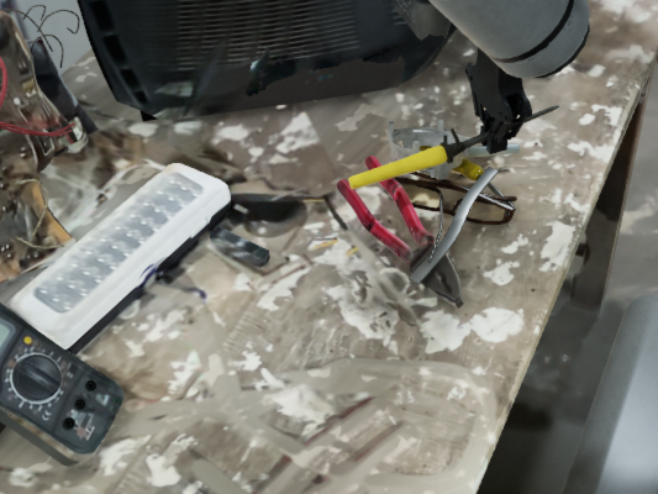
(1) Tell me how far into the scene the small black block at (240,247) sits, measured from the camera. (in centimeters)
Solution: 93.3
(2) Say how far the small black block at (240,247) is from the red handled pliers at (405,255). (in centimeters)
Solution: 16.7
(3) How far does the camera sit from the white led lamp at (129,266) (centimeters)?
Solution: 89.7
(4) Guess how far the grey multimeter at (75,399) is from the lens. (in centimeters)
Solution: 77.8
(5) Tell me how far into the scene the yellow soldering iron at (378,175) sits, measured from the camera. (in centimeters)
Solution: 86.5
